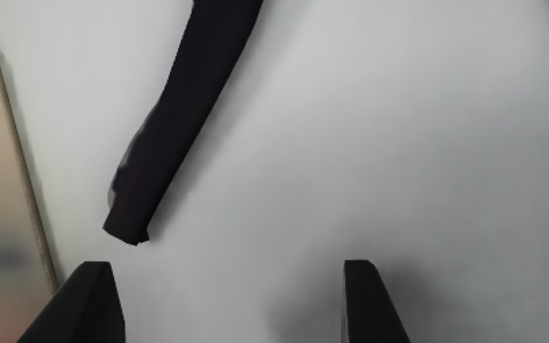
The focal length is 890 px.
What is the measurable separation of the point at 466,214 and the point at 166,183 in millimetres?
39

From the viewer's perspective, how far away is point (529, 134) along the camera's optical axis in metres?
0.111

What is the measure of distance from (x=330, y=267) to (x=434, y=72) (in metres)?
0.029

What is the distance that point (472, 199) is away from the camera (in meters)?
0.114

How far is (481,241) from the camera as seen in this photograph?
0.380 ft

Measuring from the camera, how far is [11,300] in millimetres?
123

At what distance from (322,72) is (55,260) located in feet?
0.146

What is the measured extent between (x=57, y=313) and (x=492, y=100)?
5.8 centimetres

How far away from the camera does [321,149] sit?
0.114 meters

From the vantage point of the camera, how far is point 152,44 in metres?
0.113

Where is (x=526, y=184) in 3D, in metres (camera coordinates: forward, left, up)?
(0.113, -0.032, -0.002)

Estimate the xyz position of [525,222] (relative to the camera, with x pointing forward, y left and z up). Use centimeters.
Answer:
(11.4, -3.2, -0.7)

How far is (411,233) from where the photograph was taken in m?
0.116

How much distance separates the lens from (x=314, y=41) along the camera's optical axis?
0.111 metres
